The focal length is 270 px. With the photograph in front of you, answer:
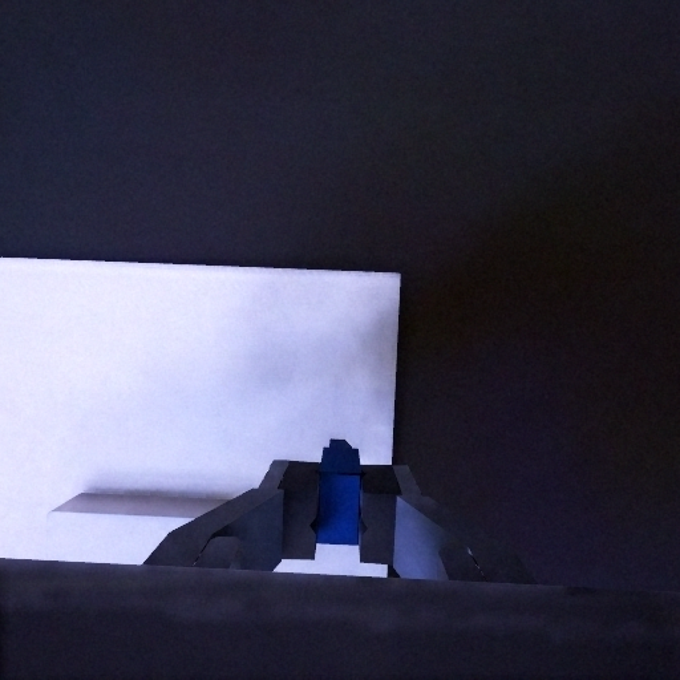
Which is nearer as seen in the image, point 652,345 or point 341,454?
point 341,454

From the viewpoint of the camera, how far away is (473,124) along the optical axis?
0.435 ft

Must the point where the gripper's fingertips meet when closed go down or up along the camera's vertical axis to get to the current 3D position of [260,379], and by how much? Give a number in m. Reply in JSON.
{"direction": "up", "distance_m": 0.026}

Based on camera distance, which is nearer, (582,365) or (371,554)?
(371,554)

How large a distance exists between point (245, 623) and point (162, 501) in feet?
0.440

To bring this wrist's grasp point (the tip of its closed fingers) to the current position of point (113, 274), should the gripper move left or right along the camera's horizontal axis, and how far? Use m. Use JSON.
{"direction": "left", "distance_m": 0.108}

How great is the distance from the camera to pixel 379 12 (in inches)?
5.19

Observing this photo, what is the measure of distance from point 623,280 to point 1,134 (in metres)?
0.314

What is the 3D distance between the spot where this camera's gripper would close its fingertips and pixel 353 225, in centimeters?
11.3

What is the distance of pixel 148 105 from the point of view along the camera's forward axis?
0.134m

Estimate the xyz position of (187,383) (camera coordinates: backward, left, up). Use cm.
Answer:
(-13.1, 7.3, -2.1)

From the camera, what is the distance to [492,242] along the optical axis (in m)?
0.134

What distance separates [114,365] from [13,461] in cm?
6.9

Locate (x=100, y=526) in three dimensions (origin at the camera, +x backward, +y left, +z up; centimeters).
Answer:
(-11.9, 10.4, -8.1)

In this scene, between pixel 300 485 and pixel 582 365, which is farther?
pixel 582 365

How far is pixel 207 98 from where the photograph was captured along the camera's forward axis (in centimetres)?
13.4

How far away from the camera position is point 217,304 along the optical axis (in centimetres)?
13.0

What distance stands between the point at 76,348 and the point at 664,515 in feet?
0.984

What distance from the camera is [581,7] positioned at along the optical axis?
131mm

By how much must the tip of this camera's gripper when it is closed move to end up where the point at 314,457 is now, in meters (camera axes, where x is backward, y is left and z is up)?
(-0.046, 0.012, -0.012)

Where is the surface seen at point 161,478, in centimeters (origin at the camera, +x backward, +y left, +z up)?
(-13.2, 8.6, -6.7)

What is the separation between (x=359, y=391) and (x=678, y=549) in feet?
0.586

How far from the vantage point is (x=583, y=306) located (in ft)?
0.440

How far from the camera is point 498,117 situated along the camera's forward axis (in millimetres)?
132

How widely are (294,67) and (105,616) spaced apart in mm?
192
